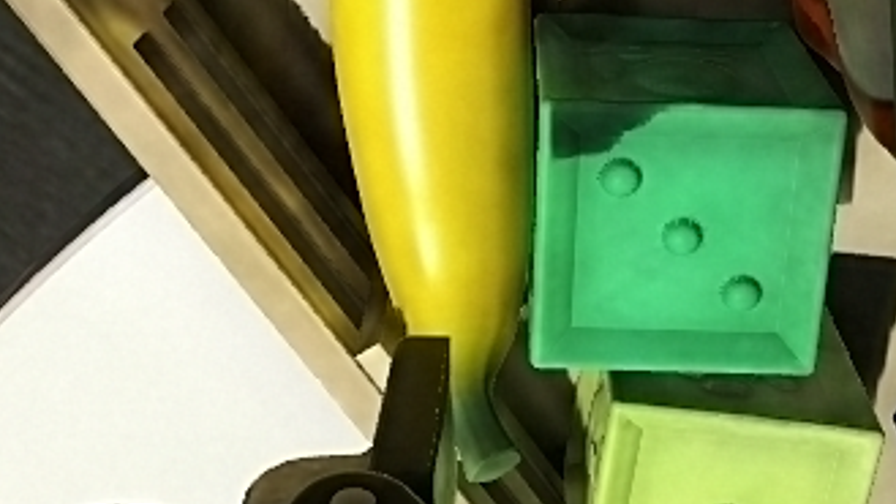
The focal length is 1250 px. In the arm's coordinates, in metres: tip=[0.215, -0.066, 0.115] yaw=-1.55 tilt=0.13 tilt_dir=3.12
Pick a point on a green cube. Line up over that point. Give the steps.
Green cube: pixel (652, 197)
Where the gripper would land: (677, 196)
Offset right in the picture ≈ -0.005 m
Offset up in the picture ≈ 0.000 m
Picture right, in the arm's axes = (cos(yaw), sin(yaw)) = (cos(-1.55), sin(-1.55)) = (0.021, -1.000)
Picture up, in the arm's axes = (-sin(yaw), cos(yaw)) = (1.000, 0.021)
Move = offset right · picture right + offset up · picture up = -0.005 · (0.021, -1.000) + 0.000 · (1.000, 0.021) = (0.000, 0.005) m
Target = tip + move = (0.215, -0.066) + (0.000, 0.005) = (0.215, -0.061) m
Distance to move = √(0.000² + 0.005²) = 0.005 m
Already lined up (within 0.02 m)? 0.005 < 0.02, so yes
